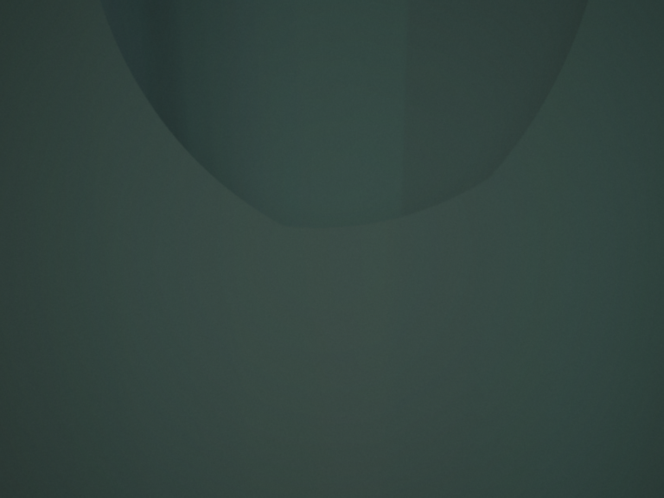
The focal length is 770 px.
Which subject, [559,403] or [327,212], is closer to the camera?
[559,403]

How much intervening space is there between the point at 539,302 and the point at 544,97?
0.06m

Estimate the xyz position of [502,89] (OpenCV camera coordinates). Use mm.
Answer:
(16, -15, 73)

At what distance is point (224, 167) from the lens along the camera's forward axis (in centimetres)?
7.8

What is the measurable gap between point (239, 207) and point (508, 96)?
6.0 centimetres

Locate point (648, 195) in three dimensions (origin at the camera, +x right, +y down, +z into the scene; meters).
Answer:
(0.008, -0.001, 0.018)

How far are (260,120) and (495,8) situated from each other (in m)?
0.03

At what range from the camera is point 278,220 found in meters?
0.08

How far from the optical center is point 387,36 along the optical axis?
0.07 meters

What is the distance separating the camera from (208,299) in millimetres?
19

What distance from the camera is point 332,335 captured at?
0.02 metres

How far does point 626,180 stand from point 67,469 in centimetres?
1.7

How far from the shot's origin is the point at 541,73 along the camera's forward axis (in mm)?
70

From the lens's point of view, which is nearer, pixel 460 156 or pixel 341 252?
pixel 341 252

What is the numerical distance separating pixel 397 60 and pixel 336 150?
0.037ft

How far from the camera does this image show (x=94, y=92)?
0.02m

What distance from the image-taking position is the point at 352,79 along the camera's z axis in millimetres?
77

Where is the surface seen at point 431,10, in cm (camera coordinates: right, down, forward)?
(0.9, -2.3, 7.3)

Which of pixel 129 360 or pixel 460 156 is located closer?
pixel 129 360

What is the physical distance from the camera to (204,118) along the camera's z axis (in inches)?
2.97
